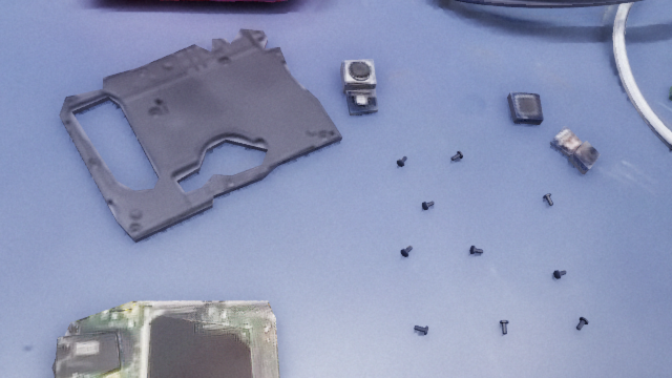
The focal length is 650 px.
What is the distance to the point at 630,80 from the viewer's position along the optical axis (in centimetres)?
20.3

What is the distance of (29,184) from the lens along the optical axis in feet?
0.524

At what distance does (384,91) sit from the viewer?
0.191m

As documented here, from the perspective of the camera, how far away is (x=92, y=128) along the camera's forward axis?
17.0cm

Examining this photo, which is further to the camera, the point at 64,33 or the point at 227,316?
the point at 64,33

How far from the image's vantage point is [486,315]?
0.525 feet

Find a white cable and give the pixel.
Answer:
(622, 70)

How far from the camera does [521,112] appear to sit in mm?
190

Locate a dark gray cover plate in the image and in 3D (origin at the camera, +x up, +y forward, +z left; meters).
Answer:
(176, 99), at (0.024, 0.175, 0.043)

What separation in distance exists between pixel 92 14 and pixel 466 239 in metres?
0.126

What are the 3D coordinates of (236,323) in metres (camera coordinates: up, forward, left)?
(-0.031, 0.147, 0.023)

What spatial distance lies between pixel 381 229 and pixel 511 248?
35 millimetres

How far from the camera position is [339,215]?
16.8 cm

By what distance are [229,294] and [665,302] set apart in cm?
11.3

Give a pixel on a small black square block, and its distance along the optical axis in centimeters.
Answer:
[519,105], 19.2 centimeters

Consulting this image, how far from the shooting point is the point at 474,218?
17.4cm

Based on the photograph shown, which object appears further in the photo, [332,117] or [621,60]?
[621,60]

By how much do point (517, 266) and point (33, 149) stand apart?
0.128 meters

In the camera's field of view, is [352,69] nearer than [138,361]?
No

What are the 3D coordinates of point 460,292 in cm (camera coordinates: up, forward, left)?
(-2.6, 16.2, -3.1)
